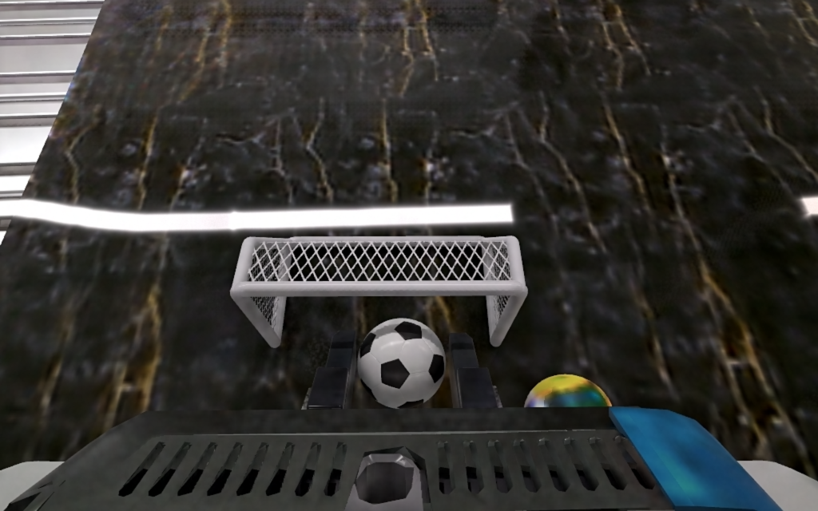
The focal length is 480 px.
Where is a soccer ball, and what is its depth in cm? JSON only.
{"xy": [395, 360], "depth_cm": 17.9}
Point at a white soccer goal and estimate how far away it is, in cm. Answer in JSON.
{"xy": [248, 305], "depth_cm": 18.8}
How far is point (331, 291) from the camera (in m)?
0.177
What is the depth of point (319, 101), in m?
0.319
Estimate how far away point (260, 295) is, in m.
0.178
